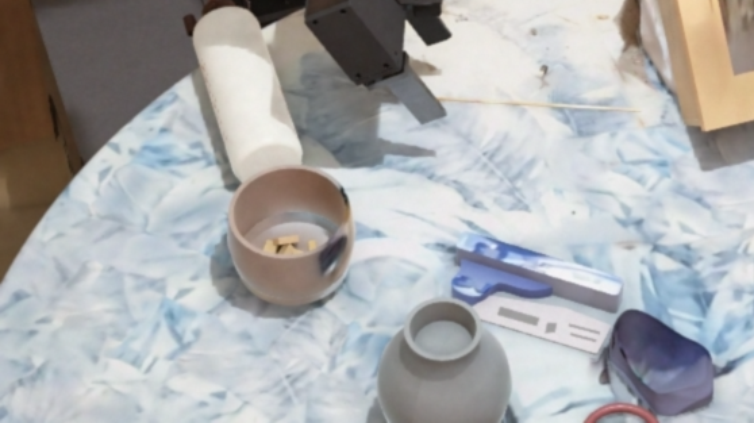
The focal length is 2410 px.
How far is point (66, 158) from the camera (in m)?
2.943
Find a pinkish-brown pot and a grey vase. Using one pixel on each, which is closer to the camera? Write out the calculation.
Pinkish-brown pot: pixel (273, 203), depth ~ 201.7 cm
Grey vase: pixel (474, 379), depth ~ 182.3 cm
Comparison: 182.3 < 201.7
Closer: grey vase
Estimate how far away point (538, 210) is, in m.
2.059
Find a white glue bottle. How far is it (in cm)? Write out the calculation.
Position in the image: (229, 54)
Edges: (212, 101), (278, 80)
Apparent span = sqrt((278 - 212)**2 + (101 - 80)**2) = 69 px
Actual span ~ 5.9 cm
Depth = focal length * actual span / apparent span = 2410 * 5.9 / 69 = 206.1 cm
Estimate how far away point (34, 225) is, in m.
2.996
